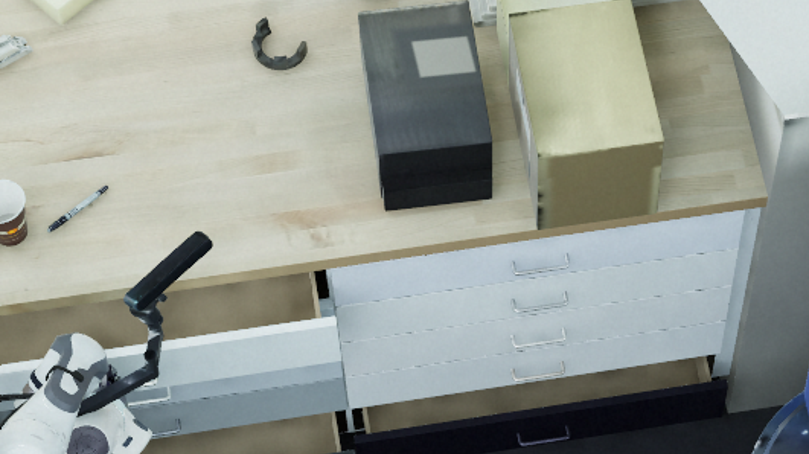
Q1. Length of the black box near (410, 64) (longest side) (m)?
A1. 0.37 m

Q2. 0.1 m wide hole, the black box near (410, 64) pass or not
True or false?
A2. false

Q3. What is the true 3D distance from the black box near (410, 64) to the drawer near (593, 287) (m)?
A3. 0.57 m

Q4. Please report the distance between the lens and the drawer near (593, 287). Use m.
A4. 4.52 m

